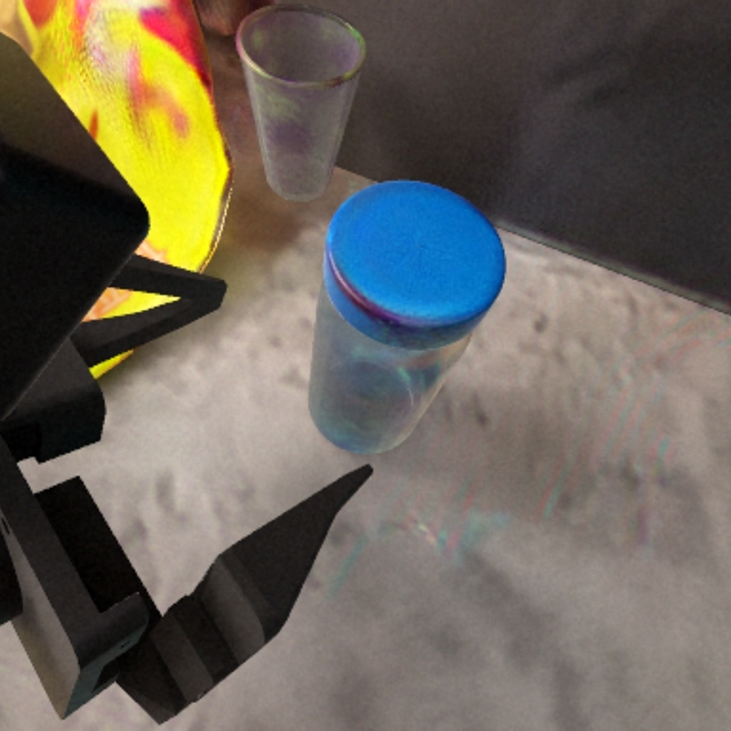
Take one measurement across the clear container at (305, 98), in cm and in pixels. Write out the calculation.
True size ≈ 5.9 cm
Opposite edges: (251, 111), (357, 87)
Size in the image = √((357 − 251)² + (111 − 87)²) = 109 px
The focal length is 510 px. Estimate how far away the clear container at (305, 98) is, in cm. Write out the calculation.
Depth = focal length × true size / size in the image = 510 × 5.9 / 109 = 27.6 cm
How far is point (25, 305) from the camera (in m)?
0.06
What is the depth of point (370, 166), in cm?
34.7
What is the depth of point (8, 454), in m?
0.10
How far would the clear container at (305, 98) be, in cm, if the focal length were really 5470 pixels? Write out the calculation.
Depth = focal length × true size / size in the image = 5470 × 5.9 / 109 = 296.1 cm
